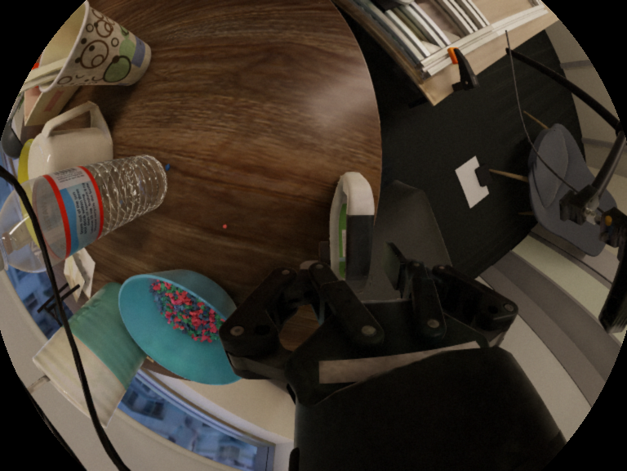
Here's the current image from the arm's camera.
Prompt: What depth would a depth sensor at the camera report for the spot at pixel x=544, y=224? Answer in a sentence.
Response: It's 35.0 in away.

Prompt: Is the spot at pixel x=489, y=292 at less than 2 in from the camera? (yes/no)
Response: No

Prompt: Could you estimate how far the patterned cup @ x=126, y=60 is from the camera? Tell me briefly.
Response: 4.6 in or so.

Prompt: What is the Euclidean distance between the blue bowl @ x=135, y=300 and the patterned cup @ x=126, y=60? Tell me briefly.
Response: roughly 10.7 in

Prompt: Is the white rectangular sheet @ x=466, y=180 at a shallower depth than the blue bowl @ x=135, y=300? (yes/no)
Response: No

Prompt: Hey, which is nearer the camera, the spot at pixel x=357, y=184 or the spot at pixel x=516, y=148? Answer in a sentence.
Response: The spot at pixel x=357, y=184 is in front.

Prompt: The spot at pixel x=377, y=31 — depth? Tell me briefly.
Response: About 13.2 in.

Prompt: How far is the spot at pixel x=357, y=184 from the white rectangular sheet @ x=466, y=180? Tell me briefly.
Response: Around 56.6 in.

